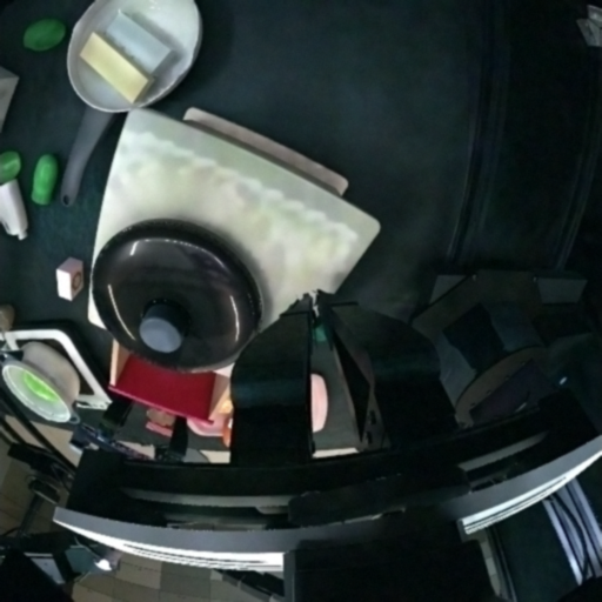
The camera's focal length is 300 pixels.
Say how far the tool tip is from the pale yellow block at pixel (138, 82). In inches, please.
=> 8.1 in
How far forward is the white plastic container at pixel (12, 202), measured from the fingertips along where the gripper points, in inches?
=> 4.4 in
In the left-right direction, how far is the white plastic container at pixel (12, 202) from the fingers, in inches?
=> left: 12.0 in
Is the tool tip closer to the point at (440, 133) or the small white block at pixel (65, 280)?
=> the point at (440, 133)
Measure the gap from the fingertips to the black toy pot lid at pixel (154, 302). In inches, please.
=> 3.5 in
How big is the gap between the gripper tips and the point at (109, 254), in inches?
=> 4.5 in
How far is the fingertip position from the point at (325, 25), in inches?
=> 8.5 in
